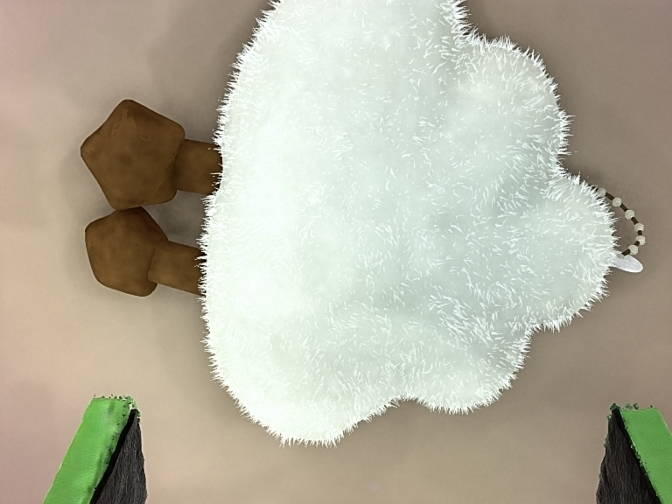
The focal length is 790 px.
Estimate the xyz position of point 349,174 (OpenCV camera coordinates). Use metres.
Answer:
(0.002, -0.013, 0.137)

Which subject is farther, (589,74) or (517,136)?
(589,74)

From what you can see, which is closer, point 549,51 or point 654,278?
point 549,51

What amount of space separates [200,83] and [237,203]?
0.120 feet

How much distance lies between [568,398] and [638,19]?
9.6cm

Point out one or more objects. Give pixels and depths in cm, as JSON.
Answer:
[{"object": "white cloud plush", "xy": [371, 222], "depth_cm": 14.0}]

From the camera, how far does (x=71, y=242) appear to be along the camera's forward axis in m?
0.187

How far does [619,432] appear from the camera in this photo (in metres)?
0.137

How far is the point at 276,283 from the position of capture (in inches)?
5.83

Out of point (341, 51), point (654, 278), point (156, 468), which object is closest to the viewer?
point (341, 51)

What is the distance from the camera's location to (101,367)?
0.204m

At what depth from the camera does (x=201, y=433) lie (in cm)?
21.3

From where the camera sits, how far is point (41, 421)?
21.2 cm

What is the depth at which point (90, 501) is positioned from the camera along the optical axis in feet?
0.396

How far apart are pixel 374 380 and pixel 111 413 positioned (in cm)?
5.1

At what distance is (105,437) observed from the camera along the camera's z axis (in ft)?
0.440

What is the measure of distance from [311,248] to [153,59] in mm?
57

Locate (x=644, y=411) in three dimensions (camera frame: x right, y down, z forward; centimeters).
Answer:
(5.4, 2.8, 14.0)
